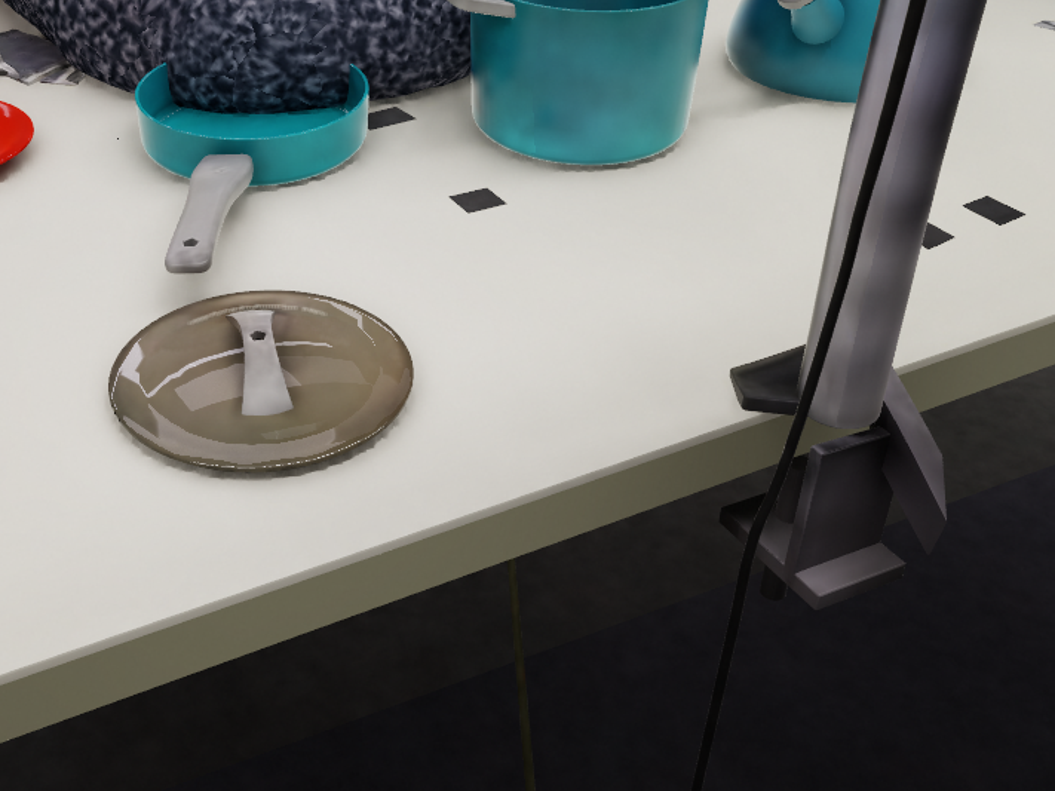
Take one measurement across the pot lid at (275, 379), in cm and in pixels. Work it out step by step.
Actual size: about 11.2 cm
Opposite edges: (108, 389), (413, 372)
Apparent size = sqrt((413 - 108)^2 + (389 - 372)^2) = 305 px
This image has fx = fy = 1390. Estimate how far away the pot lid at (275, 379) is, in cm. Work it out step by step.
Distance = focal length * actual size / apparent size = 1390 * 11.2 / 305 = 51.0 cm
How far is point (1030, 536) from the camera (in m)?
1.562
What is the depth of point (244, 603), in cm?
42.9
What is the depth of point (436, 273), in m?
0.581
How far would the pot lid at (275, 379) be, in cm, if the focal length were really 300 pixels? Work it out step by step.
Distance = focal length * actual size / apparent size = 300 * 11.2 / 305 = 11.0 cm
